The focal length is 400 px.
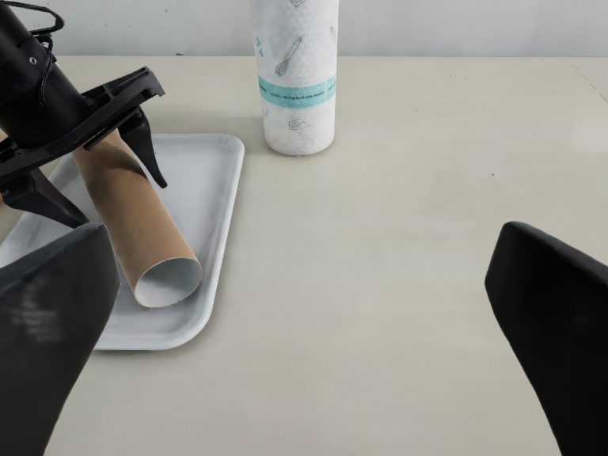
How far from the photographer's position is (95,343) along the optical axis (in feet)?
0.327

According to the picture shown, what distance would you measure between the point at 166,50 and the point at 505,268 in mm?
659

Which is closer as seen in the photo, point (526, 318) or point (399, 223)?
point (526, 318)

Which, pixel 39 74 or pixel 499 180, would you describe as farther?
pixel 499 180

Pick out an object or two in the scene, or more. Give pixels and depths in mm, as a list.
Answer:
- white paper towel roll [309, 29]: 348 mm

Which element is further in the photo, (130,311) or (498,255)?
(130,311)

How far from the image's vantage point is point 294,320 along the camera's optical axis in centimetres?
30.3

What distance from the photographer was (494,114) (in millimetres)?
496

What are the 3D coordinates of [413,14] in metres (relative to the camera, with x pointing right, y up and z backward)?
(0.157, 0.305, -0.571)

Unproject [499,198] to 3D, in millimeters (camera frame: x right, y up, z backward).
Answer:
(192, 29, -391)

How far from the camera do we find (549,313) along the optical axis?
3.33 inches

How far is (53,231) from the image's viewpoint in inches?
14.47

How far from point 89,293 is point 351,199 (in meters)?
0.318

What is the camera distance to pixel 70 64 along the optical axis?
24.40 inches

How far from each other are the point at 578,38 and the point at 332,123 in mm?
427

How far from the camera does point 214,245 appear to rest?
342mm

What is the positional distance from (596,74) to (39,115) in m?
0.673

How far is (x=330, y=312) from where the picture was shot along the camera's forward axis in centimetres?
30.7
